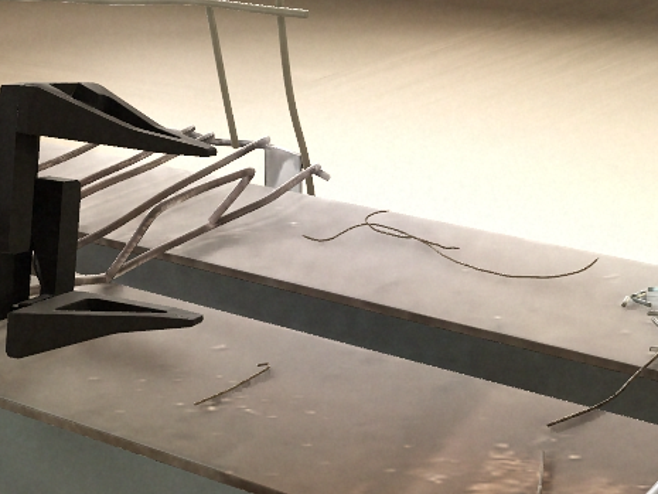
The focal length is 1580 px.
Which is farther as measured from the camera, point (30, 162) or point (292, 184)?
point (292, 184)

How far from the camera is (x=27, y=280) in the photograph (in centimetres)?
72.5

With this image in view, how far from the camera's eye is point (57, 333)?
661 mm

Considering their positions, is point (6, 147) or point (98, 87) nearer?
point (6, 147)

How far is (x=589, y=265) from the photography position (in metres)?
0.97

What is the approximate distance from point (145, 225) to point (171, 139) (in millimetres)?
299

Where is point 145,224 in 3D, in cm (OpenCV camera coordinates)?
(-11.1, -1.4, 94.8)

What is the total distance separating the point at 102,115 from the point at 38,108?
2.6cm

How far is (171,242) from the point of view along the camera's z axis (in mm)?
1032

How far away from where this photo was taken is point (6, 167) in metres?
0.65

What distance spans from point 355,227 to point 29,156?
427mm

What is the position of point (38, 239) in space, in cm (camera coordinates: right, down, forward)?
(-13.0, -0.3, 70.4)

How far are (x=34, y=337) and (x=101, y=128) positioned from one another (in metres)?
0.09

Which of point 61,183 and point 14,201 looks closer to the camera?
point 14,201

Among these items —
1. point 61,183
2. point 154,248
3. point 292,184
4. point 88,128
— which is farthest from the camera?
point 292,184

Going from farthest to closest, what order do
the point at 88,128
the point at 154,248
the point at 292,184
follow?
the point at 292,184, the point at 154,248, the point at 88,128

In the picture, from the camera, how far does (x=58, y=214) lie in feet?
2.30

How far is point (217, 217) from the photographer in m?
1.06

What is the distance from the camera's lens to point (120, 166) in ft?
3.80

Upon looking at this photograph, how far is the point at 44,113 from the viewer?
2.122ft

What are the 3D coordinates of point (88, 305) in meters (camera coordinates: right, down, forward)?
(-0.108, 0.026, 0.704)

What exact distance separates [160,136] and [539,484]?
0.779 ft

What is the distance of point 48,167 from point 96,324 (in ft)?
1.77
